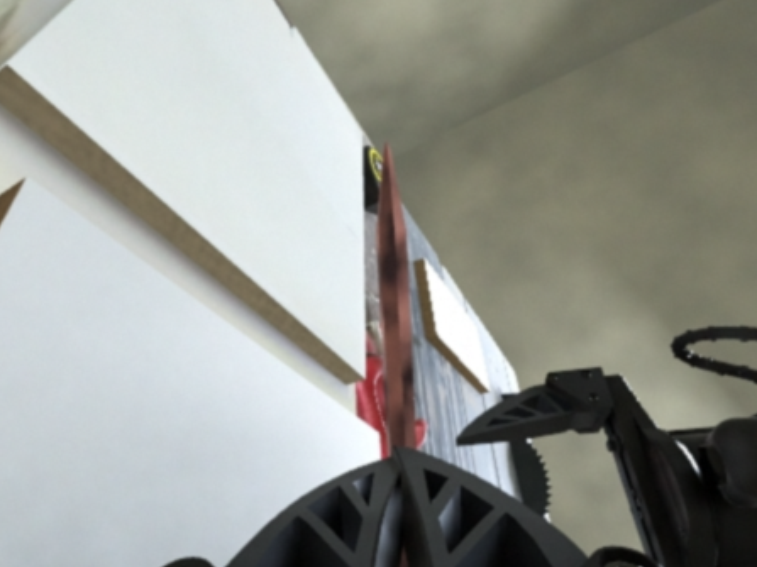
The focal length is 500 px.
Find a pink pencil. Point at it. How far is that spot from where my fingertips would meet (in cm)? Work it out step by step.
Where the fingertips would meet: at (401, 472), depth ≈ 12.1 cm
Pink pencil: at (395, 254), depth ≈ 11.0 cm
Forward = object depth − fingertip depth = 11.0 − 12.1 = -1.1 cm
Right of the fingertips ≈ -0.2 cm
Down from the fingertips ≈ -5.0 cm
Distance = √(forward² + right² + down²) = √((-1.1)² + (-0.2)² + (-5.0)²) = 5.1 cm
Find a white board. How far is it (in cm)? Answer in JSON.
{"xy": [447, 339], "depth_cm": 67.5}
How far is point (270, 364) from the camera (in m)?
0.241
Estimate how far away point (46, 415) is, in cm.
13.9
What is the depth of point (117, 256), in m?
0.178
